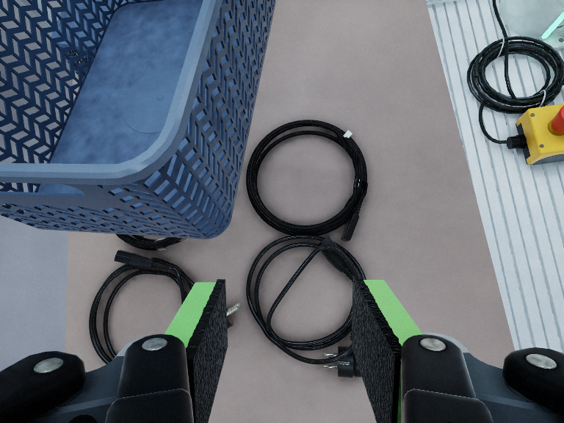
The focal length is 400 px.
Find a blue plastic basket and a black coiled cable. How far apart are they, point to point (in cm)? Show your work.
Blue plastic basket: at (171, 152), depth ≈ 18.8 cm
Black coiled cable: at (344, 362), depth ≈ 48.0 cm
Offset in the image plane ≈ 24.2 cm
Depth offset = 48.0 - 18.8 = 29.2 cm
Distance = √(offset in the image plane² + depth offset²) = √(24.2² + 29.2²) = 37.9 cm
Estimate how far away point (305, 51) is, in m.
0.638
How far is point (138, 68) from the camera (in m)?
0.402
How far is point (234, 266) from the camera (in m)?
0.563
